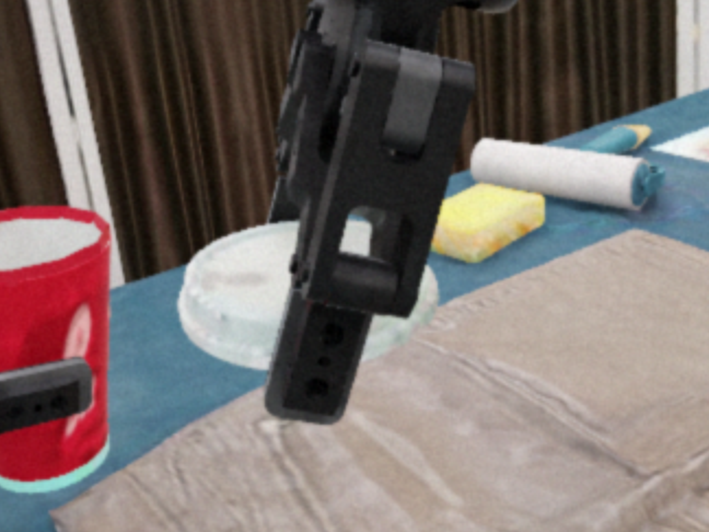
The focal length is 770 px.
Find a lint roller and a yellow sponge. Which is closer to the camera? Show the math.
Lint roller: pixel (572, 176), depth: about 69.6 cm
Yellow sponge: pixel (467, 230), depth: about 61.5 cm
Comparison: 61.5 < 69.6
Closer: yellow sponge
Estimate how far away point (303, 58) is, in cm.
20.9
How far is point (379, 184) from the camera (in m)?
0.165
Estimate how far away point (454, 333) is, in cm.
50.9
